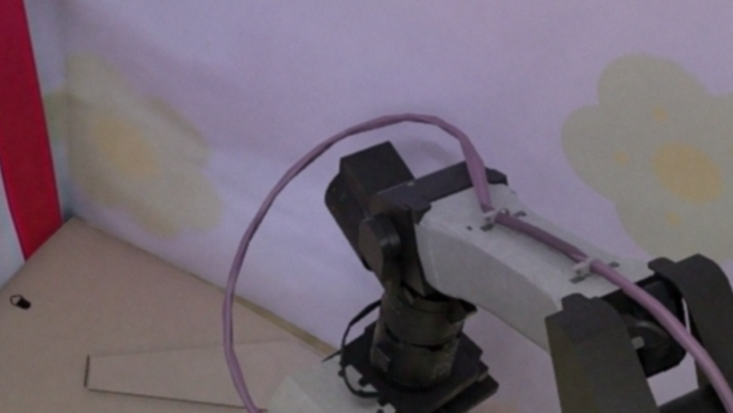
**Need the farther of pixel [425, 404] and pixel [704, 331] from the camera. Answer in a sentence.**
That would be pixel [425, 404].

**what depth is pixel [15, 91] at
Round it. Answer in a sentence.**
That's 1.20 meters.

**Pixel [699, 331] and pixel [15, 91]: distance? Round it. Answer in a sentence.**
The distance is about 0.65 meters.

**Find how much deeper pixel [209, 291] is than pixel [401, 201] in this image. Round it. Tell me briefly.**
Looks like 0.37 meters.

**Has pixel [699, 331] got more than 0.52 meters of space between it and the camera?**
Yes

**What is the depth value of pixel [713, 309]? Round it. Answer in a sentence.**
The depth is 0.75 meters.

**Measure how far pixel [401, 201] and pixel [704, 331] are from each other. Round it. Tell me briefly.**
~0.23 meters

